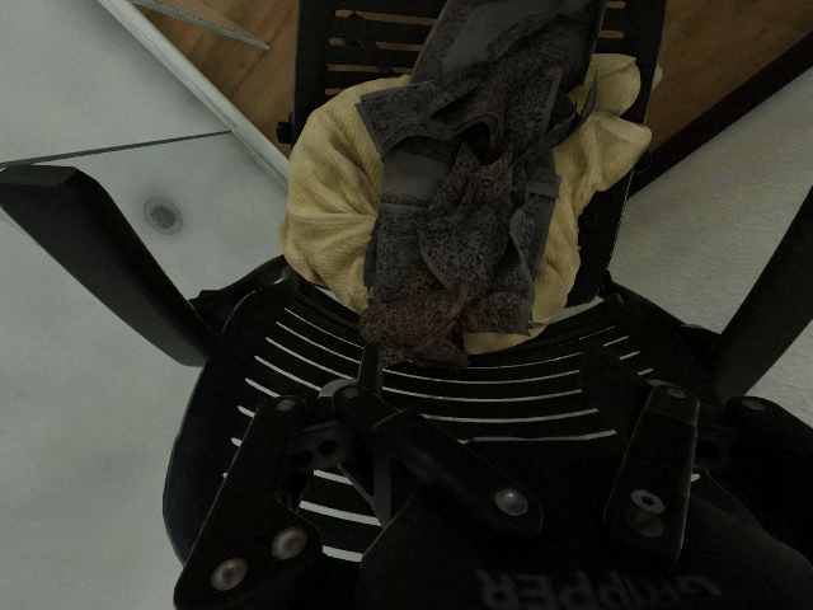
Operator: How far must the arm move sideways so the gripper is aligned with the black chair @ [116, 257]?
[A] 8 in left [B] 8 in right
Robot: [A]
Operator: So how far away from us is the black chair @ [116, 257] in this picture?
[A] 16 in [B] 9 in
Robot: [B]
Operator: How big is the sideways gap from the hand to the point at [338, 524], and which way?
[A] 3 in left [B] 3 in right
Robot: [A]
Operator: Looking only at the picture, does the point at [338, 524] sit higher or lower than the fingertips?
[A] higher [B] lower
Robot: [B]
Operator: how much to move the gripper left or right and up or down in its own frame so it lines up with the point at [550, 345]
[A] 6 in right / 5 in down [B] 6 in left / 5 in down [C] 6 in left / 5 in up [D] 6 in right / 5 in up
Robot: [A]
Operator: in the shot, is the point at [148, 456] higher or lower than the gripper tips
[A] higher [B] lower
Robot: [B]
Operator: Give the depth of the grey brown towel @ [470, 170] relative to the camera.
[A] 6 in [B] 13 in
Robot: [B]
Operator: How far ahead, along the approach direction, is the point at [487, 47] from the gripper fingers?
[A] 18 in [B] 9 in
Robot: [B]
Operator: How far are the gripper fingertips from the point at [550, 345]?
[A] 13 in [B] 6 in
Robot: [A]
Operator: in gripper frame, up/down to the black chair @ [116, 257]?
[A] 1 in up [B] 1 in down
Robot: [A]
